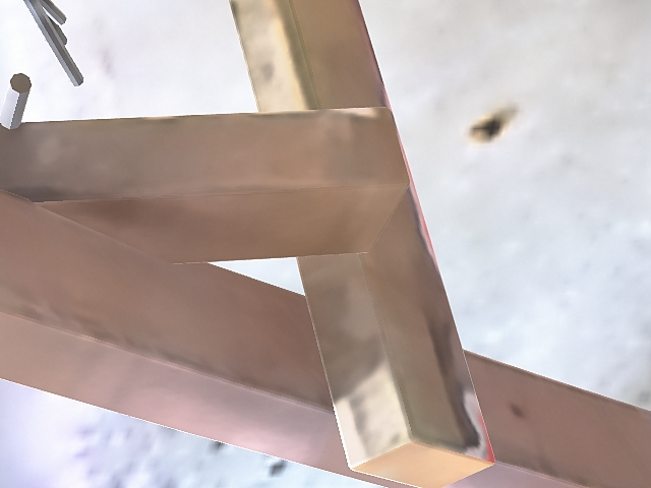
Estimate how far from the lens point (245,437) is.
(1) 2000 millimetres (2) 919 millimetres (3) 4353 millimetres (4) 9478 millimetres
(2) 919 millimetres
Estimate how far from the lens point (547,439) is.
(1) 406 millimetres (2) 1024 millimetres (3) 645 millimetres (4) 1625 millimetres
(2) 1024 millimetres
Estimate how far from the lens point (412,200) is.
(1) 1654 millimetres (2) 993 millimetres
(2) 993 millimetres
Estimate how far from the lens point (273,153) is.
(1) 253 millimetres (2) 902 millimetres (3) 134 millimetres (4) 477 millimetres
(2) 902 millimetres
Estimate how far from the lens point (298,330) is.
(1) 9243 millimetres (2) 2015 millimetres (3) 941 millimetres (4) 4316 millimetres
(3) 941 millimetres
